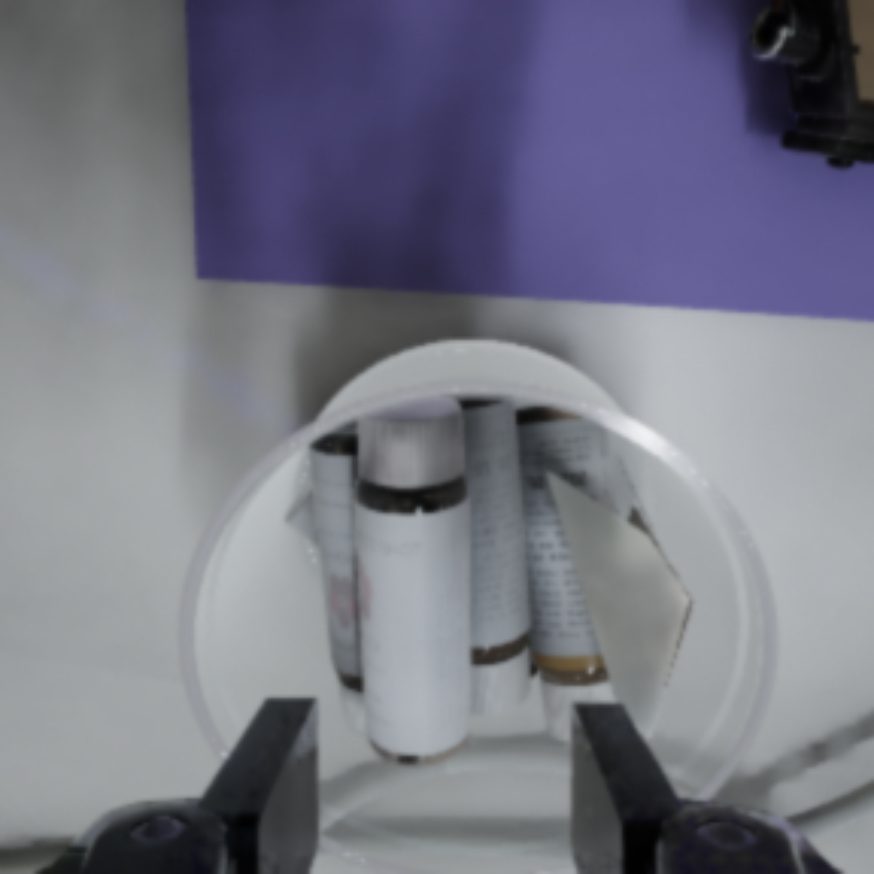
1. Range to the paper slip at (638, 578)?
188 mm
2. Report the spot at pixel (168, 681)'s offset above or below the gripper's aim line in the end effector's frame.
down 32 mm
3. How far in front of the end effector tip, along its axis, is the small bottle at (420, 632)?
53 mm
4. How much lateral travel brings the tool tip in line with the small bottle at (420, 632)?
left 5 mm
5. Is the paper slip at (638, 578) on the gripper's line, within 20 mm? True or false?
false
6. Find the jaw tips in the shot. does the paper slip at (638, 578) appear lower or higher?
higher
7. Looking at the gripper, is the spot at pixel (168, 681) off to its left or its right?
left
